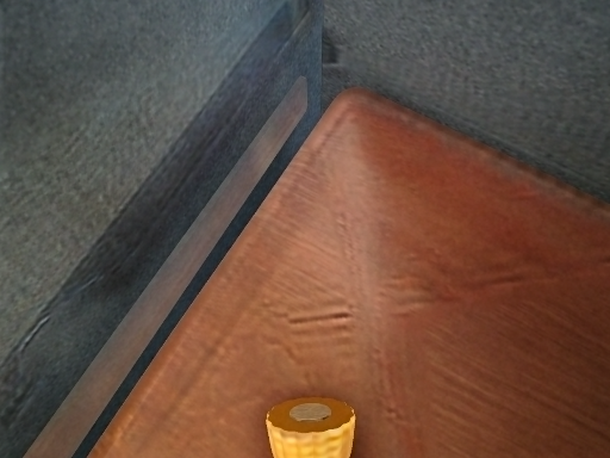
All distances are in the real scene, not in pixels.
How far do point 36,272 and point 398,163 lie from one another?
18.6 centimetres

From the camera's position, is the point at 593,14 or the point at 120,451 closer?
the point at 593,14

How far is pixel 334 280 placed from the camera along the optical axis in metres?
0.23

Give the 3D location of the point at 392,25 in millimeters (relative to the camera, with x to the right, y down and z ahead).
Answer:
(41, -96, 237)

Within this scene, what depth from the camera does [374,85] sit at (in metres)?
0.28

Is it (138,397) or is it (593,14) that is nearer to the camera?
(593,14)

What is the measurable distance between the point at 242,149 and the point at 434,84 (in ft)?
0.47

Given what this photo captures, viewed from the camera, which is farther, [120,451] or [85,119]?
[85,119]

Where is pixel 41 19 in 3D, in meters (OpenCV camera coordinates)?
(-0.110, -0.087, 0.209)

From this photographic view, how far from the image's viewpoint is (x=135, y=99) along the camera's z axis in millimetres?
258

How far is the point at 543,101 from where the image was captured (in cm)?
22.6

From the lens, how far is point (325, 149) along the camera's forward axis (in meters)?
0.26

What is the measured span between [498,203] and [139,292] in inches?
8.44

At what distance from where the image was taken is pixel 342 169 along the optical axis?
9.88 inches

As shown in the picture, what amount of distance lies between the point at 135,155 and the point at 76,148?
35 millimetres

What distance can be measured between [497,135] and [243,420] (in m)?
0.19

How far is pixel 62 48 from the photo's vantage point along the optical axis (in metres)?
0.22

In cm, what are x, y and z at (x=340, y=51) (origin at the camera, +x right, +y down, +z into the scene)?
(1.9, -9.7, 27.6)

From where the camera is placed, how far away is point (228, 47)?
30.0 cm

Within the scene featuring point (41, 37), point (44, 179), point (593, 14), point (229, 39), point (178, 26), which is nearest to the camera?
point (593, 14)

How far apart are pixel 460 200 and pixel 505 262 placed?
1.42 inches

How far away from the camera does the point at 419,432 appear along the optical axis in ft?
0.70

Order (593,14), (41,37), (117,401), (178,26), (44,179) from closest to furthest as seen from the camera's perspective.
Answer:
(593,14)
(41,37)
(44,179)
(178,26)
(117,401)
